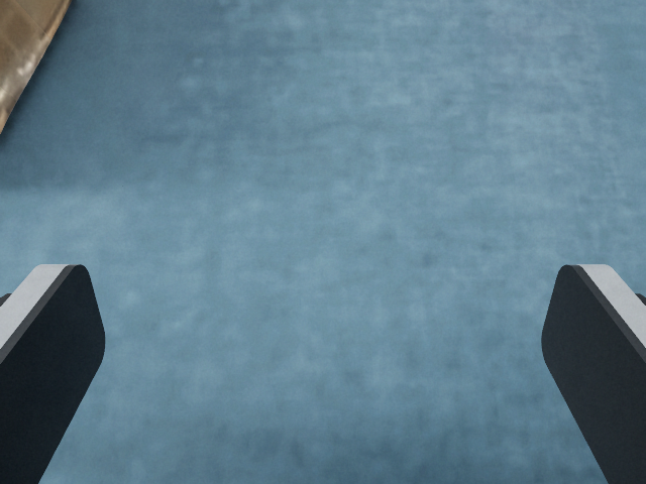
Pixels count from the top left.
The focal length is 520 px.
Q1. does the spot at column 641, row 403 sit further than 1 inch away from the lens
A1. Yes.

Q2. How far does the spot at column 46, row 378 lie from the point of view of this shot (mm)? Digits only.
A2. 81

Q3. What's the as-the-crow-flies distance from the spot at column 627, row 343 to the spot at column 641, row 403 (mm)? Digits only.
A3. 8

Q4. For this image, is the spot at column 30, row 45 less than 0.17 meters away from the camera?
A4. No.

